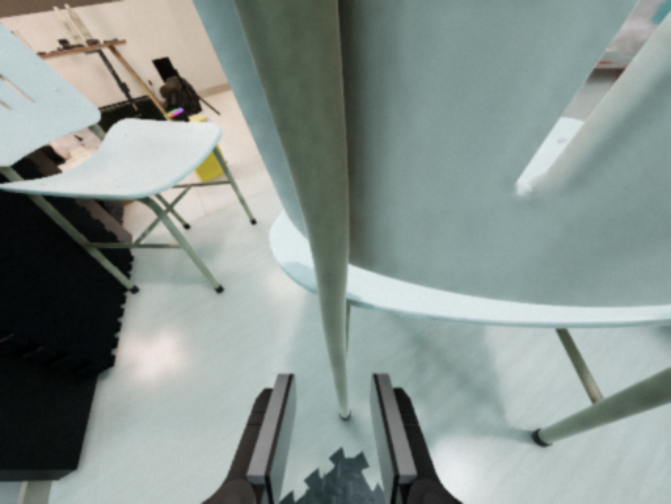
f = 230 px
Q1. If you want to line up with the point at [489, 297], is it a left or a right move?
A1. right

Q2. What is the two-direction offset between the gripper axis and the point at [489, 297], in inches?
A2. 3.5 inches to the right, 1.0 inches up

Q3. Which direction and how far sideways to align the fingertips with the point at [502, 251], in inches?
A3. 2.8 inches to the right

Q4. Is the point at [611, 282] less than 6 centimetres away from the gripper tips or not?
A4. no

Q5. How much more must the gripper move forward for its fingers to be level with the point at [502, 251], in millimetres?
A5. 19 millimetres

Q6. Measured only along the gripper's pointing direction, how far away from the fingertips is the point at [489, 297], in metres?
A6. 0.043 metres

